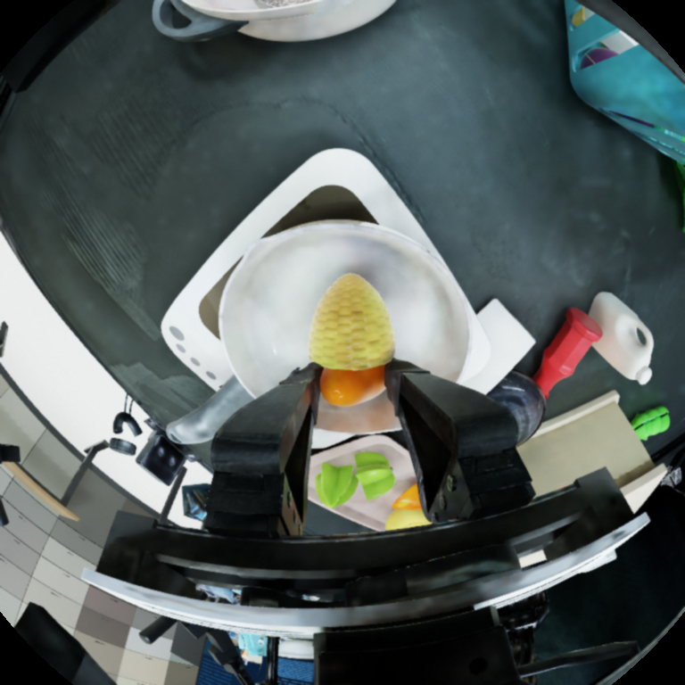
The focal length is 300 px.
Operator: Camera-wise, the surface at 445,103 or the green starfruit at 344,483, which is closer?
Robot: the surface at 445,103
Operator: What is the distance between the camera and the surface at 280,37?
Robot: approx. 89 mm
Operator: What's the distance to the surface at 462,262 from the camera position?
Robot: approx. 168 mm
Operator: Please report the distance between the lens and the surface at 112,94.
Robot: approx. 108 mm
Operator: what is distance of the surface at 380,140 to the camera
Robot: approx. 133 mm
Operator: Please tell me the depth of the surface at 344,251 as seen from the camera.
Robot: approx. 132 mm
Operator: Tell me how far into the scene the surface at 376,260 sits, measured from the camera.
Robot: approx. 134 mm
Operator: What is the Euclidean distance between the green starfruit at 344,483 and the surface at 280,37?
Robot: approx. 344 mm
